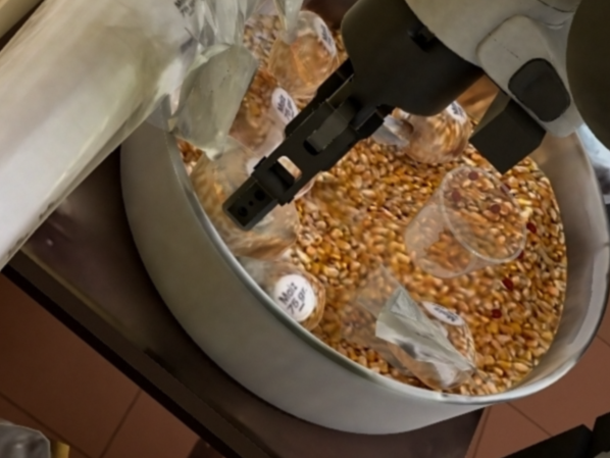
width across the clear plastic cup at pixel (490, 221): 0.07 m
